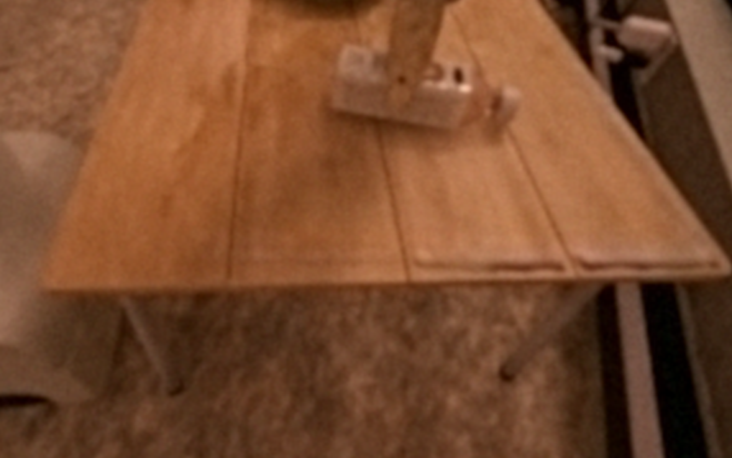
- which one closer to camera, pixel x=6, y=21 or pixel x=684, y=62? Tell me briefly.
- Closer: pixel x=684, y=62
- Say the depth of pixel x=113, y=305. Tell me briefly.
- 696 mm from the camera.
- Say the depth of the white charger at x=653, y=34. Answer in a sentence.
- I'd say 756 mm.
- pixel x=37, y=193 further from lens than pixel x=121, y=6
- no
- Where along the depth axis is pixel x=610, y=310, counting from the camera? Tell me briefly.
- About 934 mm.
